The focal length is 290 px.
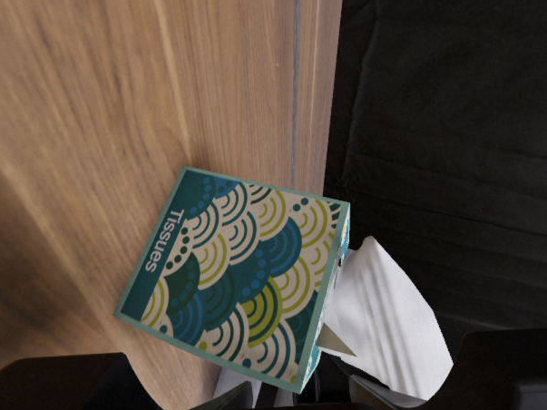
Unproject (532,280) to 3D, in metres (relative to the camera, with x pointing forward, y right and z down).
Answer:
(0.710, 0.684, 0.199)

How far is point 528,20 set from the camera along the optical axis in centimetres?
45.1

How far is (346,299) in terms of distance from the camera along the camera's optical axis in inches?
6.74

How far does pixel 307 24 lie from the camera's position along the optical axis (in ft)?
1.329

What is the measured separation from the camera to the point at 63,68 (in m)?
0.135

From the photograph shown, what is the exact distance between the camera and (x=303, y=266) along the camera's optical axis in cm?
17.7

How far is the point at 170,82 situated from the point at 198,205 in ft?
0.276

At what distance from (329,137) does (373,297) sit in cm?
60.5

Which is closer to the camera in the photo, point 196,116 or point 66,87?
point 66,87

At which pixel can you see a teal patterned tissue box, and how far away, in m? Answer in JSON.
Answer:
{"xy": [267, 261], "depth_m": 0.183}

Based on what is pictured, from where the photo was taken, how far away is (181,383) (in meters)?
0.305

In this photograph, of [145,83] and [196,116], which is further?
[196,116]

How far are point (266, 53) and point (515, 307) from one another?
3.143ft

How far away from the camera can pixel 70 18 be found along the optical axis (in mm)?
133

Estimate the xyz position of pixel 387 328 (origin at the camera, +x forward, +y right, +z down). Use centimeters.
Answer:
(16.8, 6.9, 7.4)

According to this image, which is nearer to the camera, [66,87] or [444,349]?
[66,87]

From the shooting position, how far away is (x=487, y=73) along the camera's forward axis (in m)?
0.513

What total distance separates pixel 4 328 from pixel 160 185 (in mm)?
107
